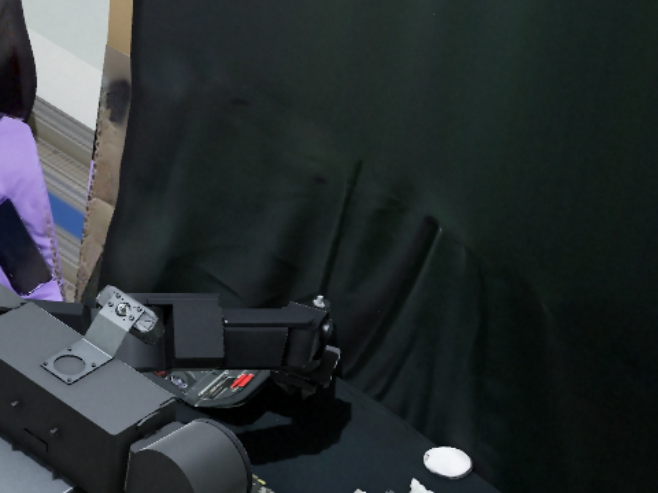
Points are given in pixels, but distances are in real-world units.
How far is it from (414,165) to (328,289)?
1.040 ft

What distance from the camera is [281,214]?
4.481 meters

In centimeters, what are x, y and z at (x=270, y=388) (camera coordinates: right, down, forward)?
(-8.8, 21.4, 452.1)

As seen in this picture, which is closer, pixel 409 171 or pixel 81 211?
pixel 409 171

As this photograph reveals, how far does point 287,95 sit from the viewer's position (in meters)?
4.373

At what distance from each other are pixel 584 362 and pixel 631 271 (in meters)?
0.188

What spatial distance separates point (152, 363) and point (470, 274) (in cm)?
48.2

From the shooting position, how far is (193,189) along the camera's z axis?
458.2 centimetres

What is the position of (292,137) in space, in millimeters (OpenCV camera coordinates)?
(-53, -160, 4401)

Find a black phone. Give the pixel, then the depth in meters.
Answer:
(3, 217), 5.044 meters

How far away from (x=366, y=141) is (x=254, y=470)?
1.667 ft

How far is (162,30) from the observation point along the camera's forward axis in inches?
175.16

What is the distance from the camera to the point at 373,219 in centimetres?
435.0

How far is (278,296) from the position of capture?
4.590 metres

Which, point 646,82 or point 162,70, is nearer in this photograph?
point 646,82

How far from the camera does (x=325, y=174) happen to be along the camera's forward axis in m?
4.387

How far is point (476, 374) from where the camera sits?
4.342 metres

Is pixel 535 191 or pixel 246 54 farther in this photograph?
pixel 246 54
